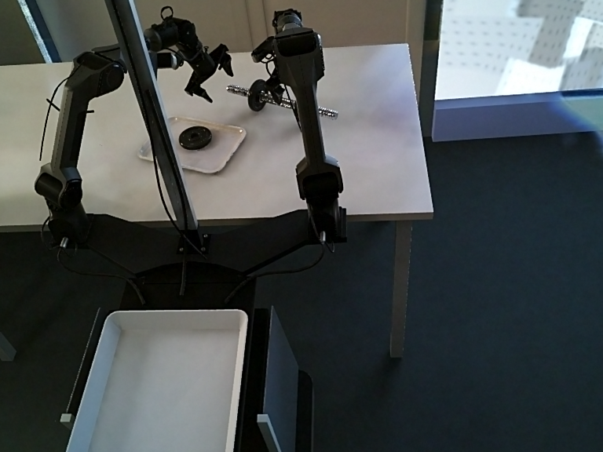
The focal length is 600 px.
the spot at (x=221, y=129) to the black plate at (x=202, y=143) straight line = 0.09 meters
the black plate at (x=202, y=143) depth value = 1.66 meters
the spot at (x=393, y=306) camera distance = 1.81 meters
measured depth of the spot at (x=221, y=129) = 1.72 meters
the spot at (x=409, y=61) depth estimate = 1.88 meters
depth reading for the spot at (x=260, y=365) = 1.23 meters
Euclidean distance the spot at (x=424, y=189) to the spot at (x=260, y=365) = 0.60 meters
